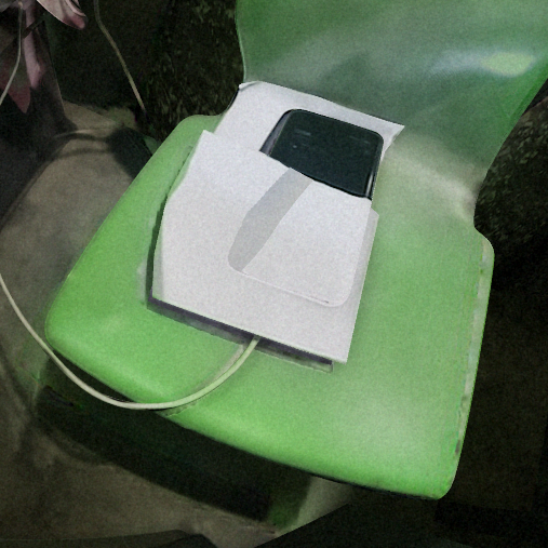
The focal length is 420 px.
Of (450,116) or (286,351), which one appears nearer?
(286,351)

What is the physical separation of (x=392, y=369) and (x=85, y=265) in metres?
0.21

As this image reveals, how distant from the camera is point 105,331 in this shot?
24.9cm

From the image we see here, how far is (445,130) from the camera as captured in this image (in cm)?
31.8

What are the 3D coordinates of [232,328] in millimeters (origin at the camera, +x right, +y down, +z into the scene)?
(-26, 33, 259)

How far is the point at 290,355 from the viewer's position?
0.847ft

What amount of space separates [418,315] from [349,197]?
96 mm

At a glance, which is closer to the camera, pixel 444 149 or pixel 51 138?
pixel 444 149

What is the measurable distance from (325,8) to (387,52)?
6.3 cm

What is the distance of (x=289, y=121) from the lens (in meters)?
0.32

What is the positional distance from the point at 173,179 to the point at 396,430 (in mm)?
232

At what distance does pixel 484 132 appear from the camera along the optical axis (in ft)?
1.00

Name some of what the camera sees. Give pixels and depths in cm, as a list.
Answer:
- green plastic chair (387, 19): 28.3 cm
- white paper sheets (198, 225): 26.5 cm

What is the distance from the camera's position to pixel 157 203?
295 millimetres

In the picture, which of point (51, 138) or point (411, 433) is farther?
point (51, 138)

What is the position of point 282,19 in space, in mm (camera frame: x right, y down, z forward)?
(-3, -207, 304)

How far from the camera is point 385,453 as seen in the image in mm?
233

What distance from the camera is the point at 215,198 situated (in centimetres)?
27.4
